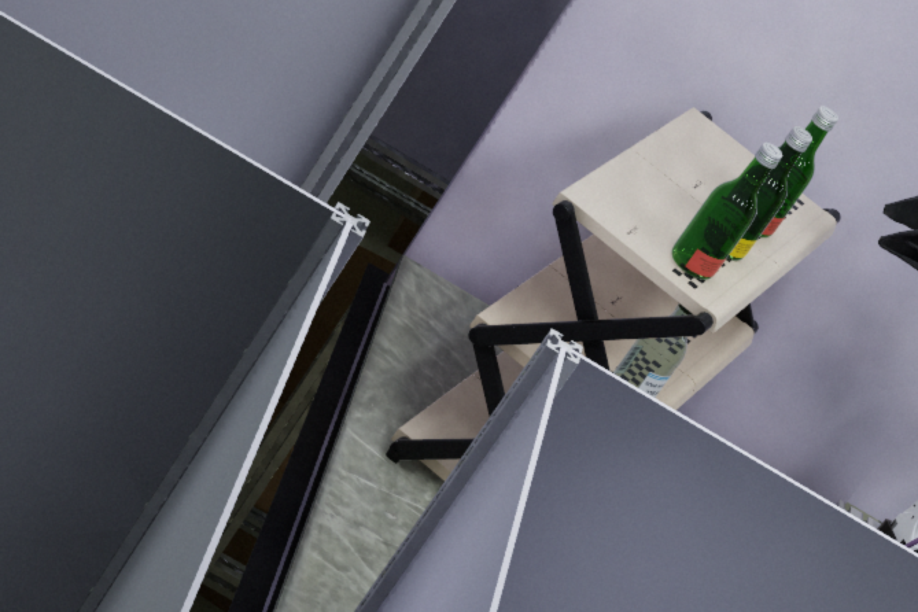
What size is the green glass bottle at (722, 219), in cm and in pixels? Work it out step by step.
Actual size ~ 16.5 cm
Edges: (685, 271), (762, 164)
Apparent size = sqrt((762 - 685)**2 + (271 - 164)**2) = 132 px
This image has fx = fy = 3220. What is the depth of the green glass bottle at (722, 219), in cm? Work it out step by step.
Depth = focal length * actual size / apparent size = 3220 * 16.5 / 132 = 402.5 cm
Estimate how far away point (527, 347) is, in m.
4.010
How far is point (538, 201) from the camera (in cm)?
448.5
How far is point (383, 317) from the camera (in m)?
4.354
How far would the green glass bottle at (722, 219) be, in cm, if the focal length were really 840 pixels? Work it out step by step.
Depth = focal length * actual size / apparent size = 840 * 16.5 / 132 = 105.0 cm
